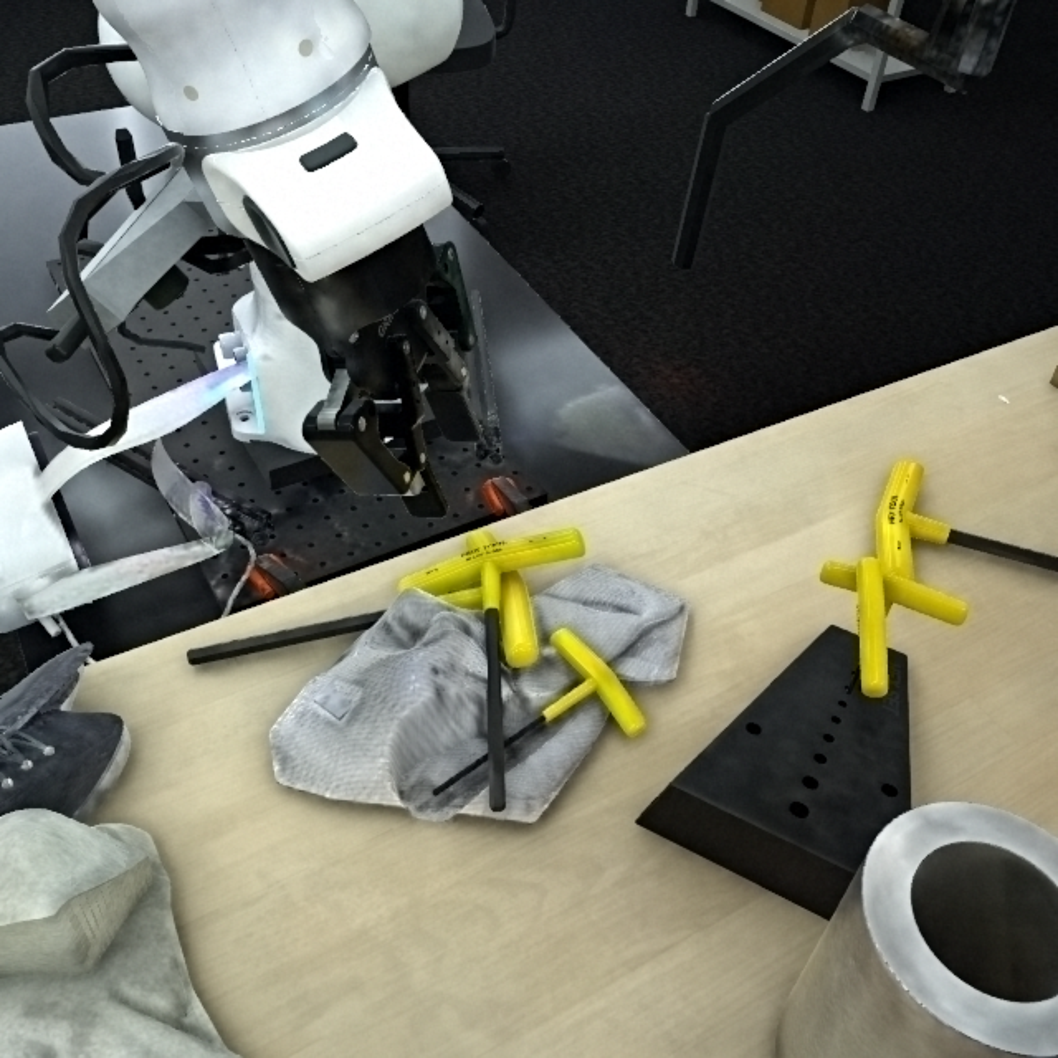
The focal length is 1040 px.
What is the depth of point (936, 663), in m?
0.68
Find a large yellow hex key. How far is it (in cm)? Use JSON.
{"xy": [202, 655], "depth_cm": 64.5}
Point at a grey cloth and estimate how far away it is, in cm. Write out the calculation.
Pixel: (384, 690)
Endpoints: (335, 662), (541, 814)
Size in the image = √((541 − 335)² + (814 − 662)²) = 256 px
Actual size ≈ 15.0 cm
Distance from the camera = focal length × actual size ÷ size in the image = 1040 × 15.0 ÷ 256 = 60.9 cm
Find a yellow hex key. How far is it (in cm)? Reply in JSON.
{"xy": [629, 721], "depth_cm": 61.9}
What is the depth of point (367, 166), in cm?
37.1
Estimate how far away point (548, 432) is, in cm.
102.8
